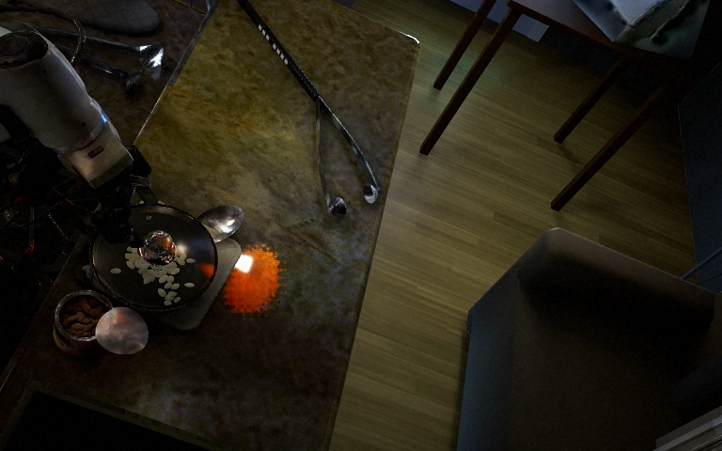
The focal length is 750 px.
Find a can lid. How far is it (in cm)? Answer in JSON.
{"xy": [133, 331], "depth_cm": 110.2}
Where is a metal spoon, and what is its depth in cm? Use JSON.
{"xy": [218, 221], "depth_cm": 133.0}
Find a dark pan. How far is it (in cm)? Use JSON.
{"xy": [86, 226], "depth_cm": 119.3}
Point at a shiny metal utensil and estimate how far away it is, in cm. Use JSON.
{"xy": [156, 53], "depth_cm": 172.0}
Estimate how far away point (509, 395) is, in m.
2.181
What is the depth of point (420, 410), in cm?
252.8
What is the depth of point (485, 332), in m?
2.537
